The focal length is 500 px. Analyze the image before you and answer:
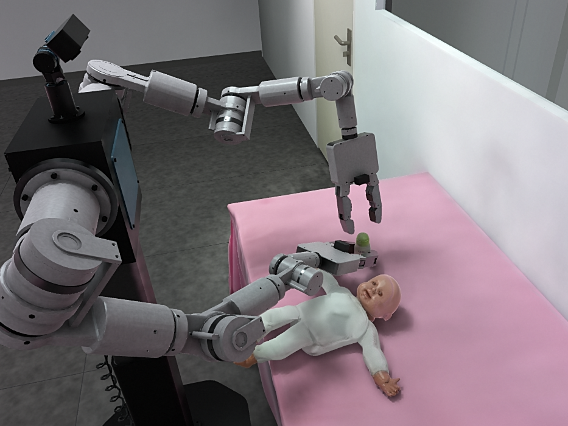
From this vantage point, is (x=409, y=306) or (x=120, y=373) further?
(x=409, y=306)

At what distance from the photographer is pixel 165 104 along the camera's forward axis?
4.651ft

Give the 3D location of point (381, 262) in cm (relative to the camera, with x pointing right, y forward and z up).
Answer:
(31.7, 163.2, -16.1)

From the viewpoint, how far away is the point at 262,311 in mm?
1133

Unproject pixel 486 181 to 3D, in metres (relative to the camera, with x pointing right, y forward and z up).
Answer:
(0.675, 1.673, 0.105)

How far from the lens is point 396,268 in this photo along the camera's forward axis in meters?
1.60

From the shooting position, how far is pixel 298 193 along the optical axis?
201.8cm

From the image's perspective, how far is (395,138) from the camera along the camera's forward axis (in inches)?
94.27

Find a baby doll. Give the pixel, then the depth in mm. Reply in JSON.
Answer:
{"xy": [312, 330], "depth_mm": 1328}

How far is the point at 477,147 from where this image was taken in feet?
5.55

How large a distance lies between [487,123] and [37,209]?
1345mm

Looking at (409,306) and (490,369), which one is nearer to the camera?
(490,369)

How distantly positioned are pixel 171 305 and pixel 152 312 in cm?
183.2

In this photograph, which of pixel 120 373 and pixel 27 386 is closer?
pixel 120 373

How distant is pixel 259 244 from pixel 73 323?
3.292 ft

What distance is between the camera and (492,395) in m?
1.20

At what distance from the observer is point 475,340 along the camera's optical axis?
133.9 cm

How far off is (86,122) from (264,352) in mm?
693
